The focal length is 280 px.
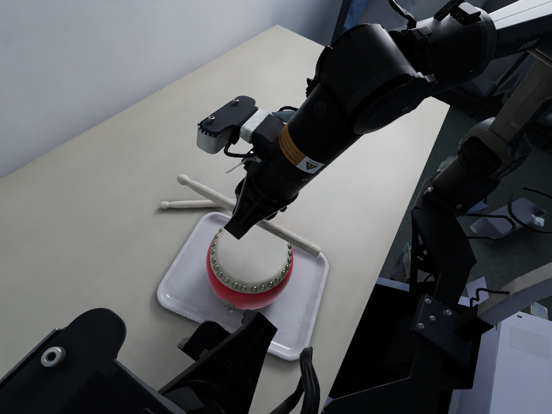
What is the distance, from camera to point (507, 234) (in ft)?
2.181

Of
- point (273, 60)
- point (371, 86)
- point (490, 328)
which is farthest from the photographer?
point (273, 60)

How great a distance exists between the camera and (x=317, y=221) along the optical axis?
1.913 ft

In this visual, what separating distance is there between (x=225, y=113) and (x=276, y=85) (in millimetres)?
631

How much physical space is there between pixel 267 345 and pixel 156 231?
1.328 ft

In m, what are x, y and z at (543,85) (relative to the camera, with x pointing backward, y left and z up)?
(-0.361, -0.349, 0.159)

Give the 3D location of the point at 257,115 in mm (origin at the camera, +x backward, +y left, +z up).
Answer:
(-281, 18, 94)

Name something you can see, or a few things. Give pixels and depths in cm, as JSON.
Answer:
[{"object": "wooden drumstick", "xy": [303, 246], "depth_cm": 36.3}, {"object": "black cables", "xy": [510, 232], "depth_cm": 67.0}]

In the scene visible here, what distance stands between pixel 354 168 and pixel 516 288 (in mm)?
404

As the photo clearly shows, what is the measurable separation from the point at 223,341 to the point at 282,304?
0.317m

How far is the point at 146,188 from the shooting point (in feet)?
1.866

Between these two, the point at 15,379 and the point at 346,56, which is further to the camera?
the point at 346,56

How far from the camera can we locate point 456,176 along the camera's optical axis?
0.567 m

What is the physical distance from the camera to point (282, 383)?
1.354 feet

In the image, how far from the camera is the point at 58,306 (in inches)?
16.81

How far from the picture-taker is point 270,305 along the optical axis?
0.471 m

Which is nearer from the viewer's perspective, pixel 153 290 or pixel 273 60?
pixel 153 290

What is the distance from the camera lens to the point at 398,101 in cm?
19.0
